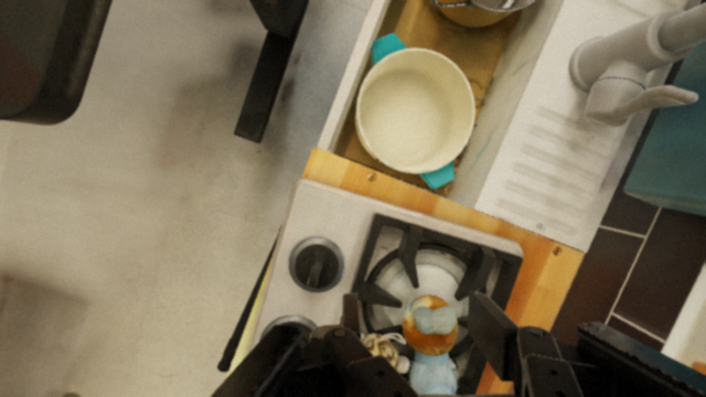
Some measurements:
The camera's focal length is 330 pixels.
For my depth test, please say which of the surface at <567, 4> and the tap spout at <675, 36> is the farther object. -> The surface at <567, 4>
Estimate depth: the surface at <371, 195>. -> Approximately 12.2 in
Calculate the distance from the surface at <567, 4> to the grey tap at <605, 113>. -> Approximately 4.7 in
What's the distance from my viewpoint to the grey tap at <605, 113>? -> Approximately 9.9 in
